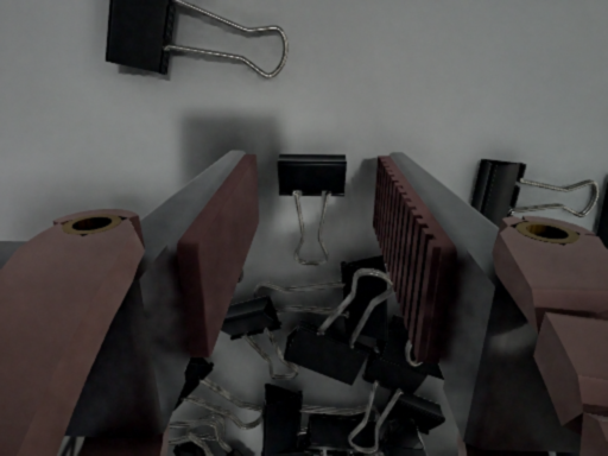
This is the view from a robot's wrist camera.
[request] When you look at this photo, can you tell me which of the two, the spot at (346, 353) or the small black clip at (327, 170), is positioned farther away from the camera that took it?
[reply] The spot at (346, 353)
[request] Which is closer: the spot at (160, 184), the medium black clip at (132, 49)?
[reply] The medium black clip at (132, 49)
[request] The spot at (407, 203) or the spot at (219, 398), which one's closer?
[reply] The spot at (407, 203)
